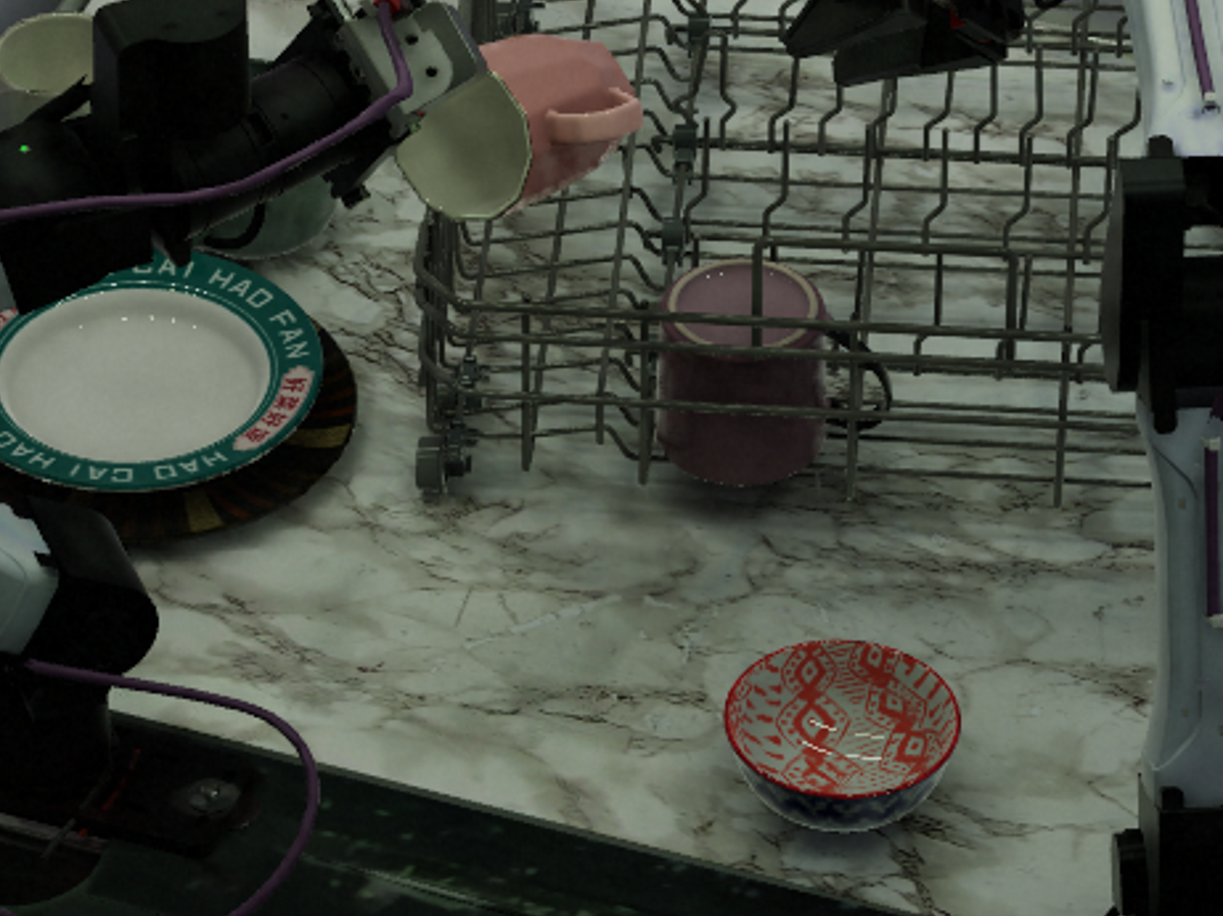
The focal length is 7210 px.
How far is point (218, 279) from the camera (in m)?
3.937
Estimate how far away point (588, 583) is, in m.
3.782
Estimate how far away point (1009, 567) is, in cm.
378.1
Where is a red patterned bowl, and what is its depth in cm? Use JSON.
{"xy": [840, 710], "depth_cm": 366.1}
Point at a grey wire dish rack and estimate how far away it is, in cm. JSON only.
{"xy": [443, 390], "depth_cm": 386.4}
